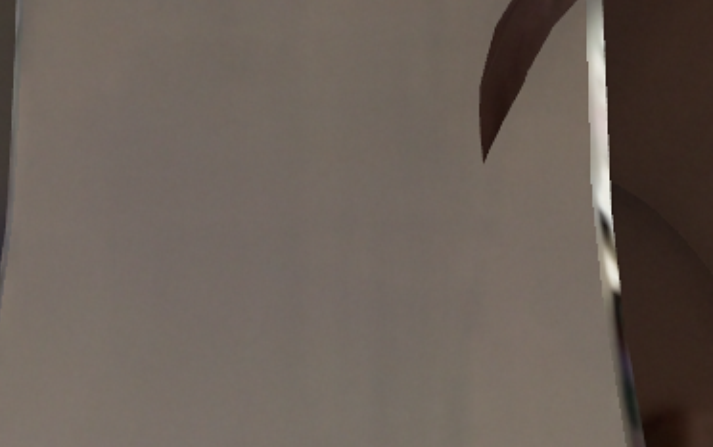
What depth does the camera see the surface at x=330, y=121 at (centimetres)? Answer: ~8.8 centimetres
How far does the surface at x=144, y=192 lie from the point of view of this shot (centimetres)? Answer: ~8.5 centimetres
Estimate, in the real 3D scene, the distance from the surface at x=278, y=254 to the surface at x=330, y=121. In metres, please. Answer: ~0.017 metres
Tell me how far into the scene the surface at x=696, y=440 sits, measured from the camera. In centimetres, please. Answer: ~12.4 centimetres
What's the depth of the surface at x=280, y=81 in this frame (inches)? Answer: ~3.6 inches
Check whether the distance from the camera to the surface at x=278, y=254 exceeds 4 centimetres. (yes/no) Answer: yes
